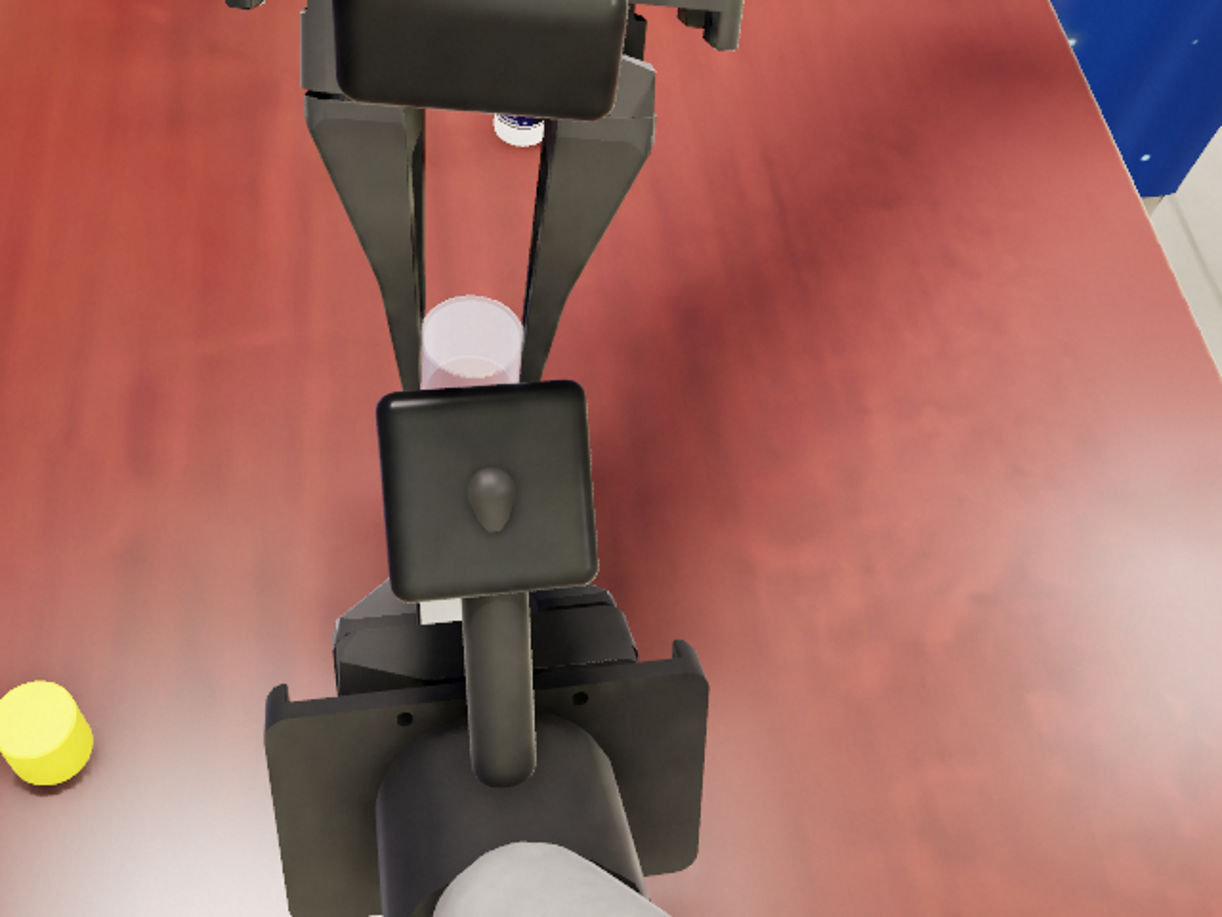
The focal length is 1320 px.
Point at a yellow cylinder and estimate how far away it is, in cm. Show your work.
Location: (37, 747)
Endpoints: (46, 682), (46, 785)
Size in the image = 785 - 682 = 103 px
Real size ≈ 3.3 cm
Depth = focal length × real size / size in the image = 1320 × 3.3 / 103 = 42.3 cm
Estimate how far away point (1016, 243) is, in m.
0.60
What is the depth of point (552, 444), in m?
0.26
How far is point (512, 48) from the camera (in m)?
0.19
